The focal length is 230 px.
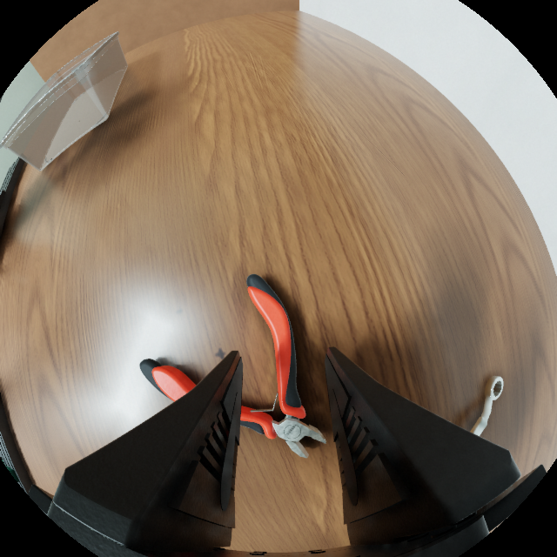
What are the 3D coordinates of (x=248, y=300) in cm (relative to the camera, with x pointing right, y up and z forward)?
(-1.8, -1.3, 13.5)

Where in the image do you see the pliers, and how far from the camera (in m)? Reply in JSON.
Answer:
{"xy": [261, 423], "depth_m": 0.103}

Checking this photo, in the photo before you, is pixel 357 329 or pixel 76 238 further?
pixel 76 238

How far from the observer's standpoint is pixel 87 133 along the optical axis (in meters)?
0.20

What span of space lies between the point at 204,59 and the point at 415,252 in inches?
16.00

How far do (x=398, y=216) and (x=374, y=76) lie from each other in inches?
9.52

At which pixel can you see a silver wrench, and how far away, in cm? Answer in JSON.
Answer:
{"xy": [479, 428], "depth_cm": 9.1}

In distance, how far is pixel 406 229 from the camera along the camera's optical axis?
0.14 metres

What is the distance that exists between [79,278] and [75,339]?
0.05 m

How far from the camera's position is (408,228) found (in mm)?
144

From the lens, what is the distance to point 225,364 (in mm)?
73

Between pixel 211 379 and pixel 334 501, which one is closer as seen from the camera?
pixel 211 379

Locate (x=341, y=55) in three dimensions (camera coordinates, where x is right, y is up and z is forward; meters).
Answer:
(0.098, 0.348, 0.224)

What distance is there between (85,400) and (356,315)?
0.22 meters

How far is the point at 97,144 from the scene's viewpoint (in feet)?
0.62

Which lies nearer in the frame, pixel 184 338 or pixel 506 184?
pixel 184 338

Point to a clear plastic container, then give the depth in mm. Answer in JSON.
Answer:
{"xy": [81, 117], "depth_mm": 171}

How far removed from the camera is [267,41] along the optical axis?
0.807ft

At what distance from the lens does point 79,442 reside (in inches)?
4.21

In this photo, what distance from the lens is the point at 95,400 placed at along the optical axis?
0.12m
